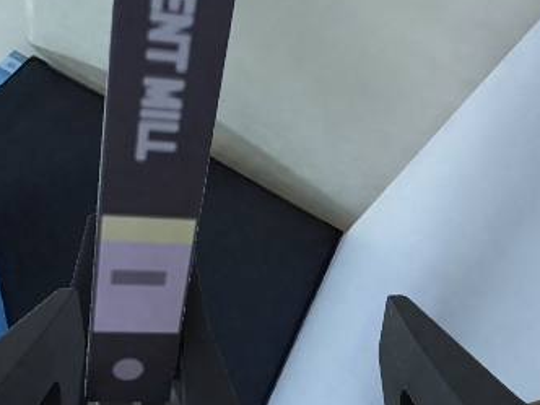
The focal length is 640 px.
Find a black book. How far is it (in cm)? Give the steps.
Position in the image: (150, 124)
Edge pixels: (104, 107), (216, 115)
Apparent span = √((216 − 104)² + (115 − 107)²) = 112 px
Real span ≈ 2.7 cm
Depth = focal length × real span / apparent span = 640 × 2.7 / 112 = 15.4 cm
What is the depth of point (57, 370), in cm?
9.6
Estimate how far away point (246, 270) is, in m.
0.532
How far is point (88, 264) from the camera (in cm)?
20.7
